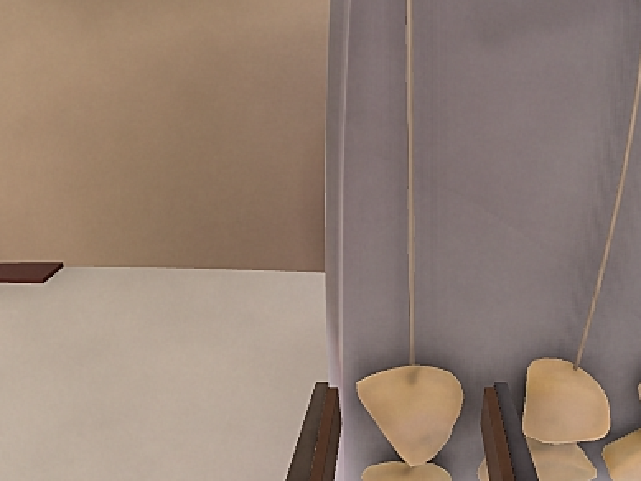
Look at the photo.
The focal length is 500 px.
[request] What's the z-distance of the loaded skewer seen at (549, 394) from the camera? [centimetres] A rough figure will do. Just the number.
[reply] 13
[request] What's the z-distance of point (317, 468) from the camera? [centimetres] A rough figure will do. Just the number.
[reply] 11
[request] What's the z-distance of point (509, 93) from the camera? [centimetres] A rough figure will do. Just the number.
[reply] 12
